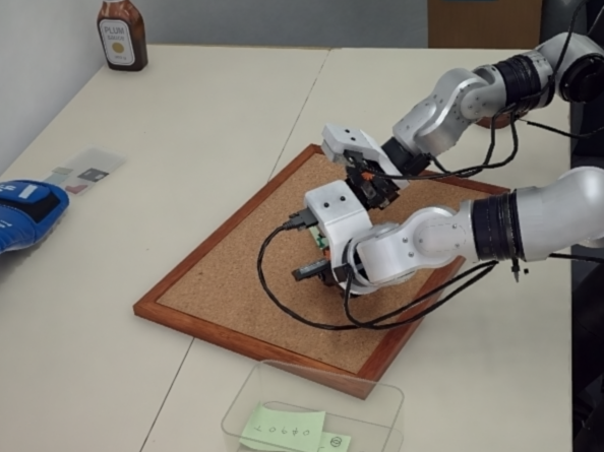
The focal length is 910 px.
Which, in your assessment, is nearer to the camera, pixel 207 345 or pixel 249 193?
pixel 207 345

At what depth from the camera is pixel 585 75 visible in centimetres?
104.4

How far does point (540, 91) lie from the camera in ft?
3.40

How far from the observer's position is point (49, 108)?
1481mm

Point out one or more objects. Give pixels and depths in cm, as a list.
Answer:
- green notes [322,449]: 85.6 cm
- brown sauce bottle [127,54]: 156.9 cm

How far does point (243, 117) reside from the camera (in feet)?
4.67

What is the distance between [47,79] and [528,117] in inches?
29.86

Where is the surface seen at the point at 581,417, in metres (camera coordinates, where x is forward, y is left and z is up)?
(1.364, -0.415, -0.286)

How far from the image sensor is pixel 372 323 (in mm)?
925

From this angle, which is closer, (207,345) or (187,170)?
(207,345)

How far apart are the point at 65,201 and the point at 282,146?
32.2 cm

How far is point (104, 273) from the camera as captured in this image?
1.12 m

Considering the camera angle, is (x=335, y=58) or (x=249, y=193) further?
(x=335, y=58)

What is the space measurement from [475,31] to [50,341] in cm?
166.3

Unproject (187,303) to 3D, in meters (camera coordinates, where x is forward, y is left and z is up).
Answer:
(1.036, 0.130, -0.088)

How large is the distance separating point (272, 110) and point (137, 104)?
229mm

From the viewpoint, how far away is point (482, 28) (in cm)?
236.2

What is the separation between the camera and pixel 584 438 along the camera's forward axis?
1.10 metres
